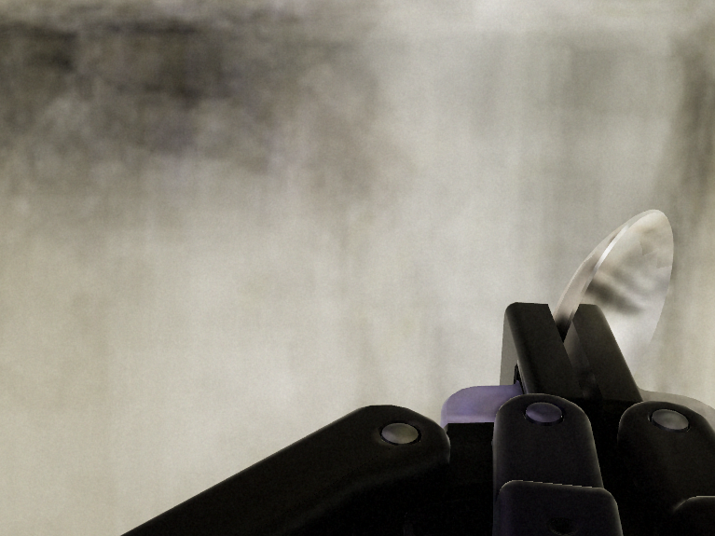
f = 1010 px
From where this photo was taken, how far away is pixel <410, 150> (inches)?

9.2 in

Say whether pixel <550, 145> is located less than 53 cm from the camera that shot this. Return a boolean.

True

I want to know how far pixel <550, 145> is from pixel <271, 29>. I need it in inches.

2.9 in

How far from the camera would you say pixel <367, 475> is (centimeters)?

11.3 cm

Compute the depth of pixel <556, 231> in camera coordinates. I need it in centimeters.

24.9 cm

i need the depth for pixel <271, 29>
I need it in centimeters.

21.6 cm

